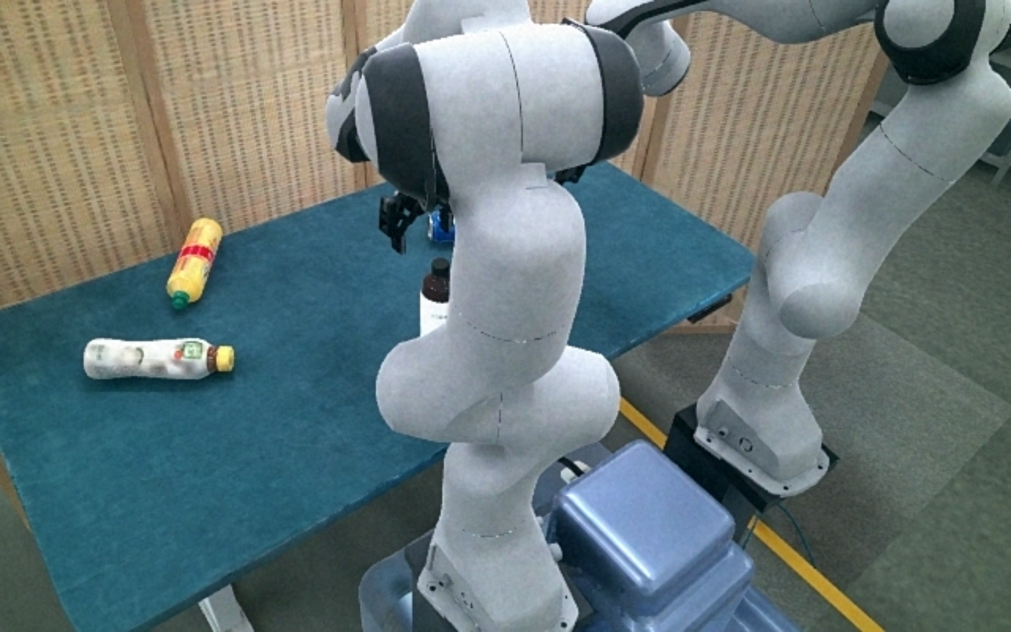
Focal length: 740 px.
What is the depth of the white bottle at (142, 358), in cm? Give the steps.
Physical span ≈ 20.0 cm
Edges: (84, 358), (216, 358)
Apparent span = 216 - 84 = 132 px
Distance = focal length · physical span / apparent span = 740 · 20.0 / 132 = 112.1 cm
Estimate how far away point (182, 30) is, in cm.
152.6
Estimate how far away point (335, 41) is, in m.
1.752
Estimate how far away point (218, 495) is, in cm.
106.8
